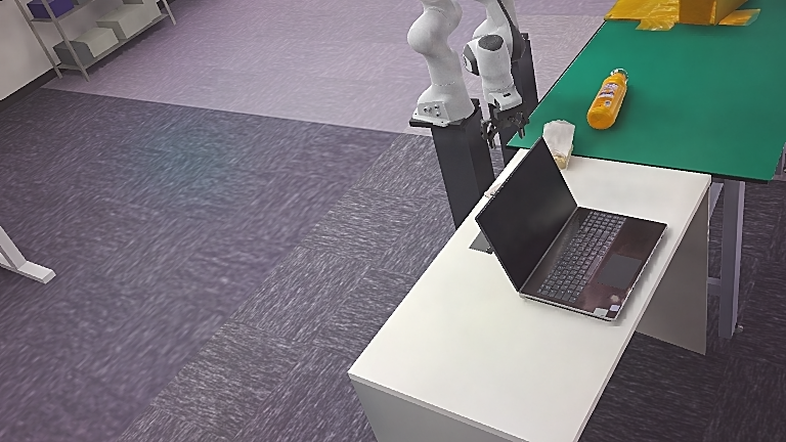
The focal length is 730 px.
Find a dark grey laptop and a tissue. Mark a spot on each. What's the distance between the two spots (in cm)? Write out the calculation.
Dark grey laptop: at (590, 242), depth ≈ 195.3 cm
Tissue: at (558, 129), depth ≈ 234.2 cm
Gap in the image plane ≈ 35.3 cm
Depth gap = 234.2 - 195.3 = 38.9 cm
Distance = sqrt(gap in the image plane^2 + depth gap^2) = sqrt(35.3^2 + 38.9^2) = 52.5 cm
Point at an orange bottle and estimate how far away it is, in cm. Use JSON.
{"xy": [601, 105], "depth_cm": 234.2}
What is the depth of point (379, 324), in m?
3.000
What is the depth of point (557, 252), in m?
1.958
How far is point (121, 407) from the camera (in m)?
2.993
